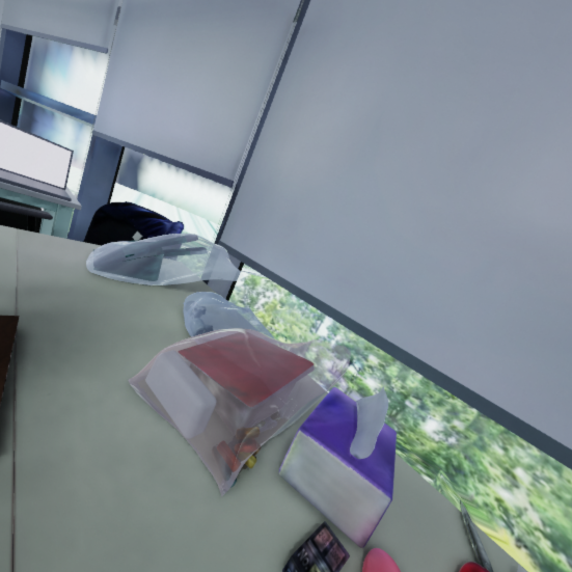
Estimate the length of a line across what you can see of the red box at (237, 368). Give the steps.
Real size ≈ 15.2 cm
Endpoints: (205, 333), (289, 426)
Size in pixels = √((289 - 205)² + (426 - 333)²) = 125 px
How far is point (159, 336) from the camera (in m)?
0.40
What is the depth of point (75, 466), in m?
0.19
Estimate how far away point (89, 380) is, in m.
0.27
